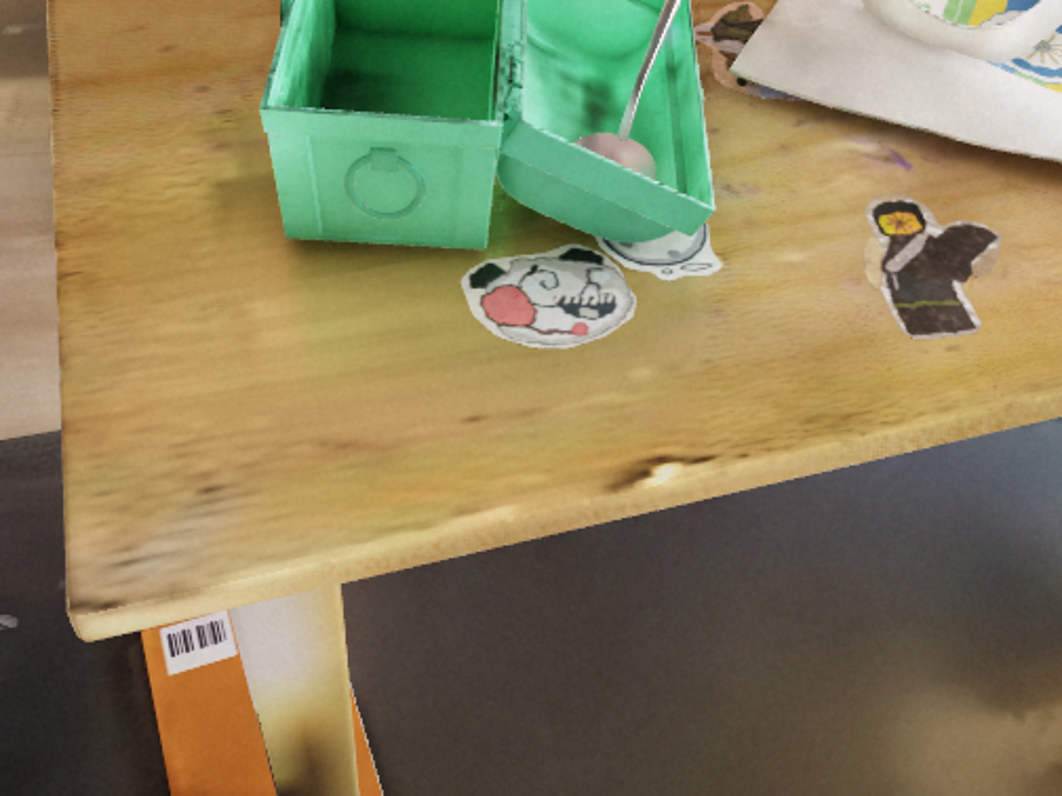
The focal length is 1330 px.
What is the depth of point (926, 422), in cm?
42.9
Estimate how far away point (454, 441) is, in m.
0.406
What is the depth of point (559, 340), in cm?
44.0
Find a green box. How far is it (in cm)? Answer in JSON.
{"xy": [390, 20], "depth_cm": 54.4}
